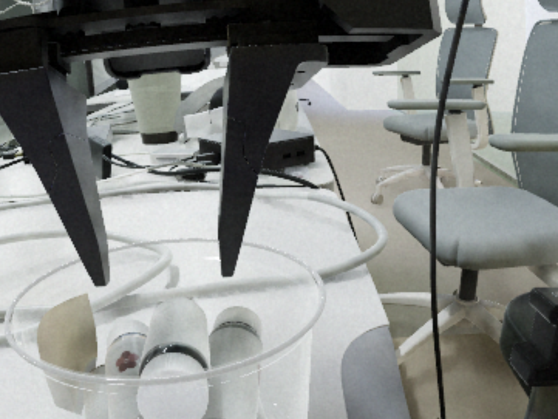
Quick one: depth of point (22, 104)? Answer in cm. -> approx. 15.0 centimeters
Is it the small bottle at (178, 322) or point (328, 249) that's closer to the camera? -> the small bottle at (178, 322)
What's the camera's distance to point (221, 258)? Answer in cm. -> approx. 17.9 centimeters
